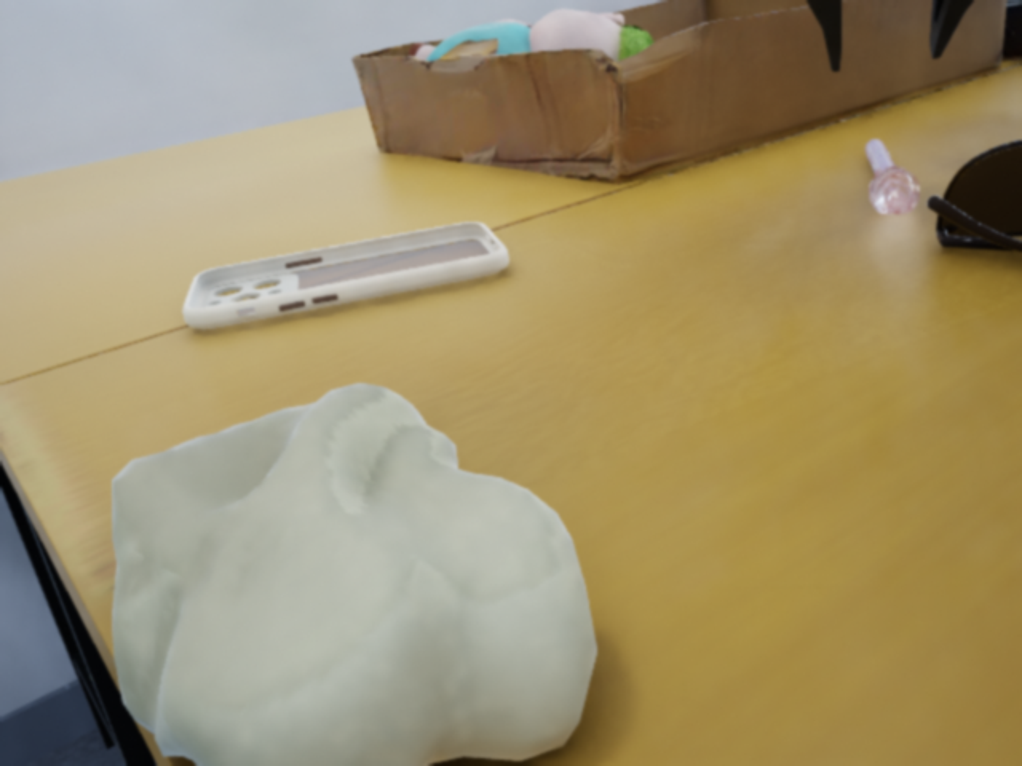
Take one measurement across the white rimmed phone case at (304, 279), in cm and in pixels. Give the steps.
Real size ≈ 15.7 cm
Edge pixels: (183, 303), (501, 243)
Size in pixels = √((501 - 183)² + (303 - 243)²) = 324 px
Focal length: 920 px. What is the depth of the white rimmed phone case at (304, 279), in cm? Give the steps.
Depth = focal length × real size / size in pixels = 920 × 15.7 / 324 = 44.6 cm
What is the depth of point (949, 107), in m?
0.67
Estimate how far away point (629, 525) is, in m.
0.22
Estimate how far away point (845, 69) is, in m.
0.66
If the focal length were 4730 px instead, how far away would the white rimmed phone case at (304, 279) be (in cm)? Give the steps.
Depth = focal length × real size / size in pixels = 4730 × 15.7 / 324 = 229.2 cm
